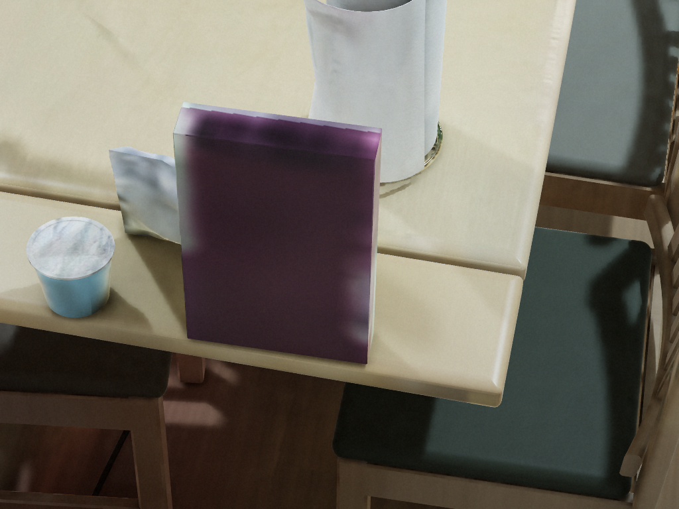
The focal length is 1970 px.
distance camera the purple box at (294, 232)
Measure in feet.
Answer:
Approximately 6.6 ft.
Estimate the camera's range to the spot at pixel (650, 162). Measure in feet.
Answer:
Approximately 9.1 ft.
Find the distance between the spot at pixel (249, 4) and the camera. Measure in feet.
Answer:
Approximately 8.4 ft.
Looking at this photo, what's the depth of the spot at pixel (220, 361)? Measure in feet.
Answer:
Approximately 10.3 ft.
